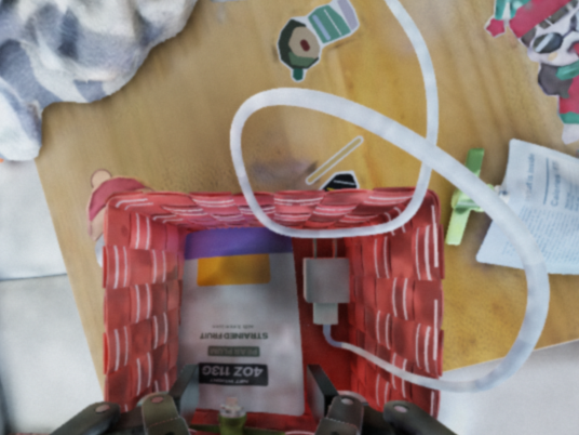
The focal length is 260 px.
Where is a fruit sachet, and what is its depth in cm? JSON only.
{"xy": [247, 263], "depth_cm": 15.8}
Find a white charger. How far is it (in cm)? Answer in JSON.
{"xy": [325, 293], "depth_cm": 15.8}
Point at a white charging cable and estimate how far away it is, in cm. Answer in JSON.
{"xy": [462, 176], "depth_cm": 5.2}
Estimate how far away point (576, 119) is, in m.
0.171
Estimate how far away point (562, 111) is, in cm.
17.2
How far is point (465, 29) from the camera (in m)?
0.177
